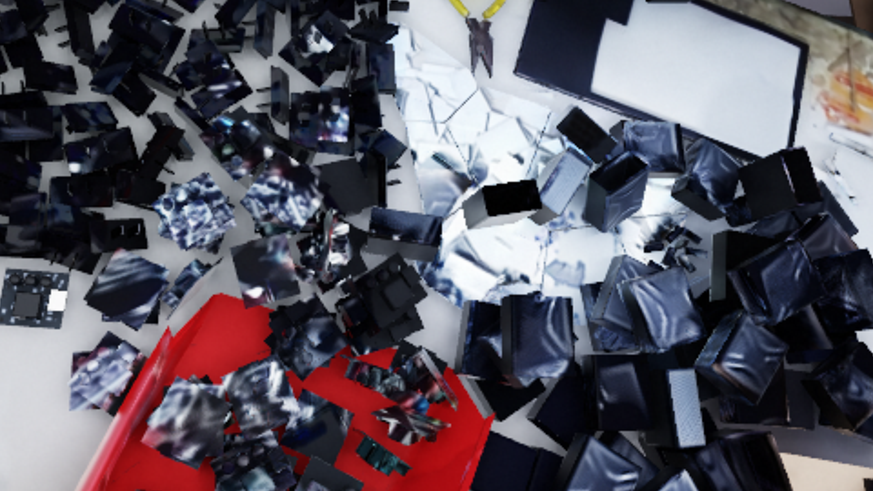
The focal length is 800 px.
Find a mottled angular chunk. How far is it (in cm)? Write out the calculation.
Pixel: (291, 180)
Opposite edges: (262, 171), (316, 210)
Span in pixels = √((316 - 262)² + (210 - 171)²) = 67 px
Physical span ≈ 4.4 cm
Depth = focal length × physical span / span in pixels = 800 × 4.4 / 67 = 52.5 cm
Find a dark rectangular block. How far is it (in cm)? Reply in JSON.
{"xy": [64, 222], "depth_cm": 53.5}
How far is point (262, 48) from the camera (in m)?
0.609
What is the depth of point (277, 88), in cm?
60.0
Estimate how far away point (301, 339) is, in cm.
53.2
